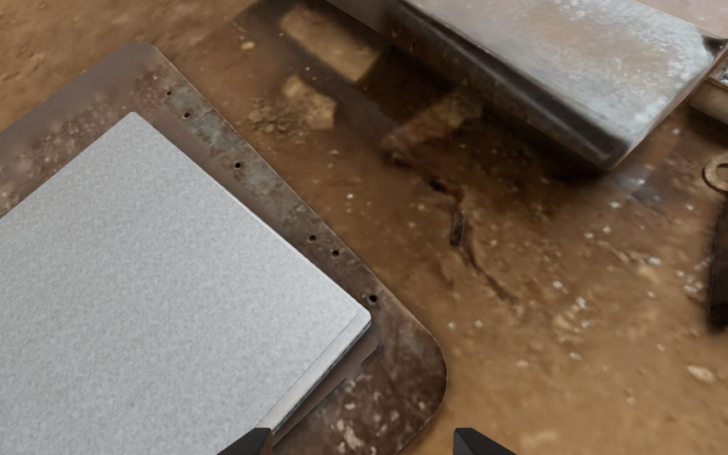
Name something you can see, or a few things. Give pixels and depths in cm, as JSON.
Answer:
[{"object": "brown tray", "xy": [724, 100], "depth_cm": 33.1}, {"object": "small tan ring", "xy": [713, 163], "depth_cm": 32.4}, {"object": "grey rectangular block", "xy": [641, 57], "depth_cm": 32.0}]

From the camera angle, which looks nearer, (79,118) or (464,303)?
(464,303)

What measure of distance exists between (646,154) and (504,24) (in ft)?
0.514

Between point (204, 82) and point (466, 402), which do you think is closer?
point (466, 402)

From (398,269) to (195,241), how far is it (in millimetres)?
166

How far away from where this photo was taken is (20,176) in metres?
0.409

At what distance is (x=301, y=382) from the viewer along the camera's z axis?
268mm

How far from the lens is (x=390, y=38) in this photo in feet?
1.412

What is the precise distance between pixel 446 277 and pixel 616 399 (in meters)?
0.130

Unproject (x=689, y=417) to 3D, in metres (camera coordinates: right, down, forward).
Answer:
(0.198, 0.116, 0.256)

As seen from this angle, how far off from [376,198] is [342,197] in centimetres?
3.0

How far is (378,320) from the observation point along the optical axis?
29.6cm

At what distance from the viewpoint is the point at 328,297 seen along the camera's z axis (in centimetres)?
29.0

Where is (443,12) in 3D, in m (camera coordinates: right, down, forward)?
(0.069, -0.191, 0.371)

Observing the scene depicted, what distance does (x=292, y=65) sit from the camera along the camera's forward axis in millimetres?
441

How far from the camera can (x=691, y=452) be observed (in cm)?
24.8

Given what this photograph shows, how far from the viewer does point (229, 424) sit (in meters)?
0.260

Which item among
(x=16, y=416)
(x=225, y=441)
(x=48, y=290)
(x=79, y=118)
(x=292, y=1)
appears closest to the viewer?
(x=225, y=441)
